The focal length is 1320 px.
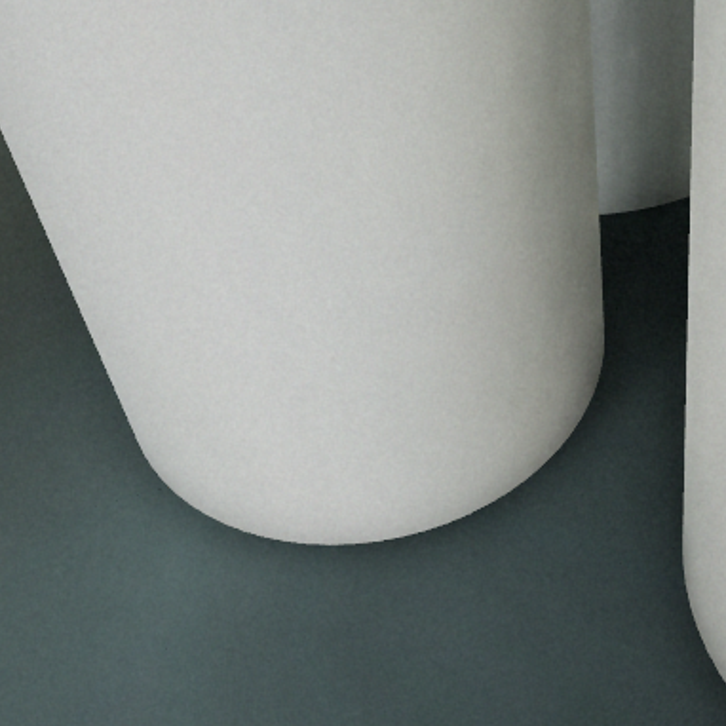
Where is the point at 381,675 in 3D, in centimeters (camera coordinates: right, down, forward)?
(0.3, 4.4, 18.8)

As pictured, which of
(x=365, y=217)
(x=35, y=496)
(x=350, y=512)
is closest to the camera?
(x=365, y=217)

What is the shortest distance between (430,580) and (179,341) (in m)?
0.053

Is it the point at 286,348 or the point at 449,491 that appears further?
the point at 449,491

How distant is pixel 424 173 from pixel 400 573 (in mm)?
69

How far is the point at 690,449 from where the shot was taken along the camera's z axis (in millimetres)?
165

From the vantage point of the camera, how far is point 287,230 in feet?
0.513

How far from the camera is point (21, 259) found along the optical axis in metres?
0.262

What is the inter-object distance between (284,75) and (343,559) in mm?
87

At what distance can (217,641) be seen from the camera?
19.6 cm

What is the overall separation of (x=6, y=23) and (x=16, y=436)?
0.330 ft

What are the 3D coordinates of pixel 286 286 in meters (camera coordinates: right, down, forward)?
(-0.009, -0.010, 0.163)

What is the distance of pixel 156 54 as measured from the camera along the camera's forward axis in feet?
0.456

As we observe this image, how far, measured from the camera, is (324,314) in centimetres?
16.7

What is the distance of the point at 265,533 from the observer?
206 mm

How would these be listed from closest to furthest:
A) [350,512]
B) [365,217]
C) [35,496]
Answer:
[365,217] < [350,512] < [35,496]

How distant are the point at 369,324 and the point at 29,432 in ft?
0.283

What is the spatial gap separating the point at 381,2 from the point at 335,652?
9.7 centimetres

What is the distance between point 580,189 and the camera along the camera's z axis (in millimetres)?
182

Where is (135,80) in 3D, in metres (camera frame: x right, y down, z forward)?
(-0.025, -0.031, 0.143)

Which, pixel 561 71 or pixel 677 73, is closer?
pixel 561 71

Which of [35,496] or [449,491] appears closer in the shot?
[449,491]

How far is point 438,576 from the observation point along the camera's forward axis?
19.7 cm
